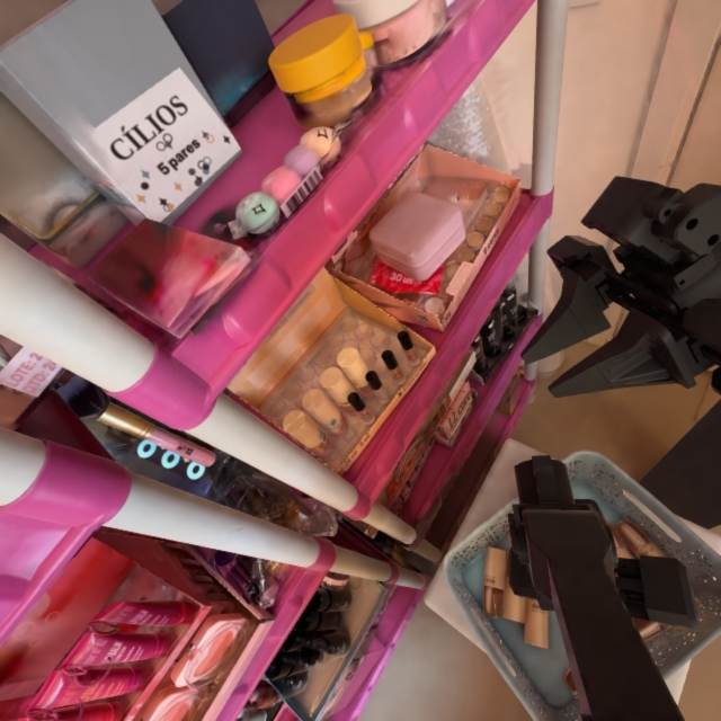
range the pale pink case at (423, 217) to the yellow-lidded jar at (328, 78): 28.0 cm
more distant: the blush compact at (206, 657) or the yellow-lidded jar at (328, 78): the blush compact
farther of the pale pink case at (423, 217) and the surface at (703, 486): the surface at (703, 486)
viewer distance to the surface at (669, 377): 24.6 cm
